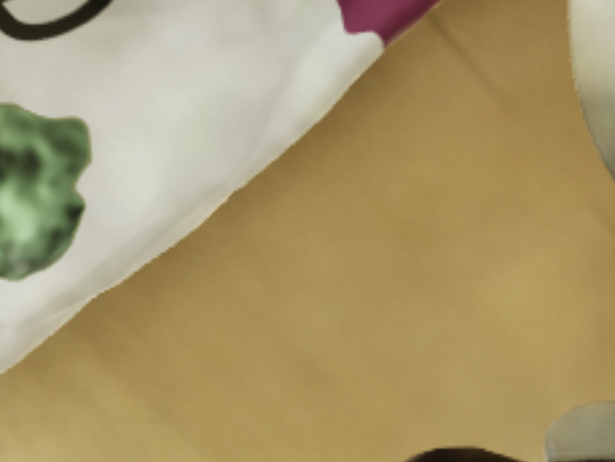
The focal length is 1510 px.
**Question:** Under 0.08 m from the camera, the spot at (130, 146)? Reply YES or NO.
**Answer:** NO

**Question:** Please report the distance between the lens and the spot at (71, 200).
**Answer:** roughly 0.171 m

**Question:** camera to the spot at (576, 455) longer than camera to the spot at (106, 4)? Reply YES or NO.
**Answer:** NO

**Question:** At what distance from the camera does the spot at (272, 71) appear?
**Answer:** roughly 0.165 m

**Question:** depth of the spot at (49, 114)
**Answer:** roughly 0.169 m

